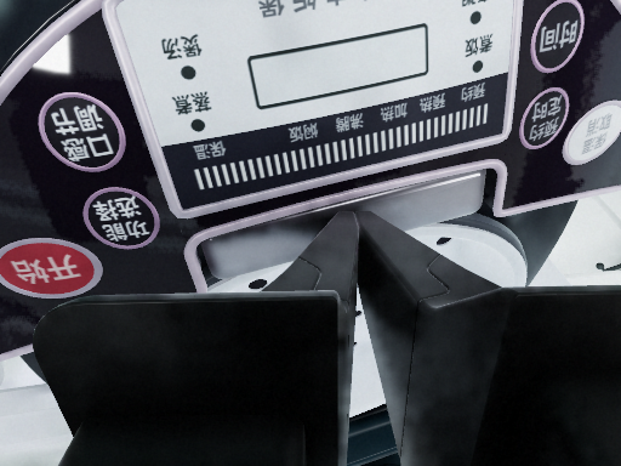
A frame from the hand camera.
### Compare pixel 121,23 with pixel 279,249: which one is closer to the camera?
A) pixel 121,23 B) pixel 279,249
A

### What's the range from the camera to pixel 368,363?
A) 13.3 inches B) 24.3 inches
A

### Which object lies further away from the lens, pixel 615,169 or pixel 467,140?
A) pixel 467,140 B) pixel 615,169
B

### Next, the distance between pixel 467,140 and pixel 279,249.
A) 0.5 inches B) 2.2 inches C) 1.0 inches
B

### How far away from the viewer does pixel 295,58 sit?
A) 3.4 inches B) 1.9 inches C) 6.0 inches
A

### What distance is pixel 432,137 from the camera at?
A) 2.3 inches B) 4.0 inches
B

